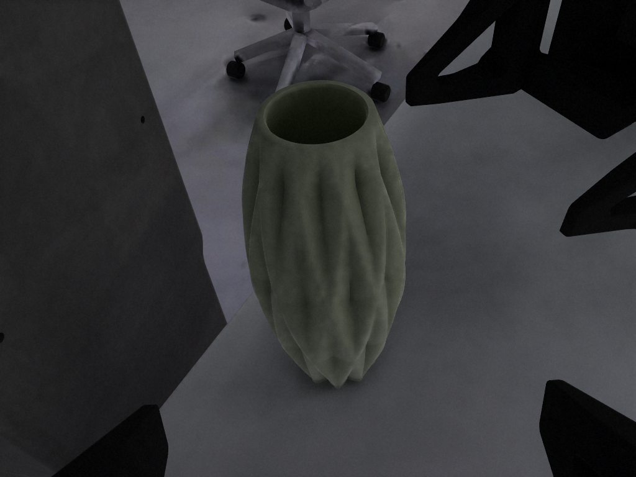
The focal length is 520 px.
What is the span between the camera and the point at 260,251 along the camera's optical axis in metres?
0.15

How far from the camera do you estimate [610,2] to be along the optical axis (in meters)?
0.22

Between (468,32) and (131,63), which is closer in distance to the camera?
(468,32)

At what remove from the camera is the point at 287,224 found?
0.14 m

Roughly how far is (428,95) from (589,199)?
0.09 metres

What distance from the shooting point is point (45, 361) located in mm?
225

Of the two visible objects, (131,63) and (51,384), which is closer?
(51,384)

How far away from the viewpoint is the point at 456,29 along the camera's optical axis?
21.0cm

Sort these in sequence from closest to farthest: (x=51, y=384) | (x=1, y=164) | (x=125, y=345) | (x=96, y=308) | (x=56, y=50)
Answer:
1. (x=1, y=164)
2. (x=56, y=50)
3. (x=51, y=384)
4. (x=96, y=308)
5. (x=125, y=345)

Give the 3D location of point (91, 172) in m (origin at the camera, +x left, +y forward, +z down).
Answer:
(0.106, 0.243, -0.031)

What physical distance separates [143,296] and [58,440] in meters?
0.09

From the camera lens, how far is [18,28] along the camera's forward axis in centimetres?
19.1

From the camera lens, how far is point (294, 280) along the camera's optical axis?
151 mm

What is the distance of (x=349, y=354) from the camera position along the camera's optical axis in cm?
17.8

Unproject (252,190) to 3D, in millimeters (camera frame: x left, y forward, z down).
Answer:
(19, 147, -14)

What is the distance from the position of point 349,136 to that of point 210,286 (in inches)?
11.97

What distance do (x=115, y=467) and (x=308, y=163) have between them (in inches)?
3.03
